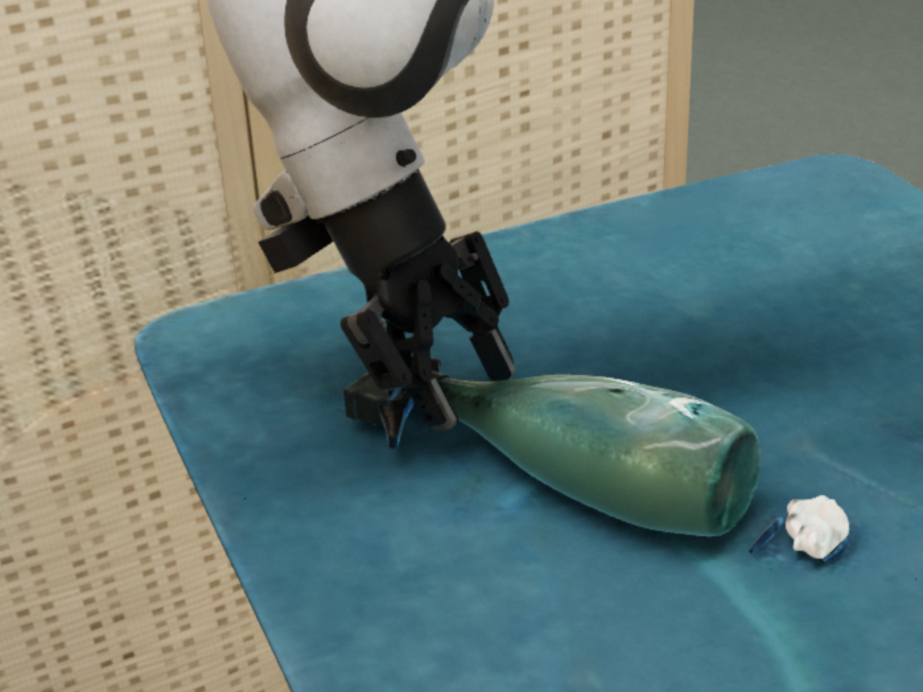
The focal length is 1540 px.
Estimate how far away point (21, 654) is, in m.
1.50
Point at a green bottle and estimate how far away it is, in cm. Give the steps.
Position in the image: (619, 429)
Edges: (581, 503), (612, 379)
Apparent size = √((612 - 581)² + (503 - 379)²) = 128 px
Real size ≈ 8.5 cm
Depth = focal length × real size / apparent size = 1540 × 8.5 / 128 = 102.3 cm
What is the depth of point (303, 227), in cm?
107.8
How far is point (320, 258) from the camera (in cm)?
145.6
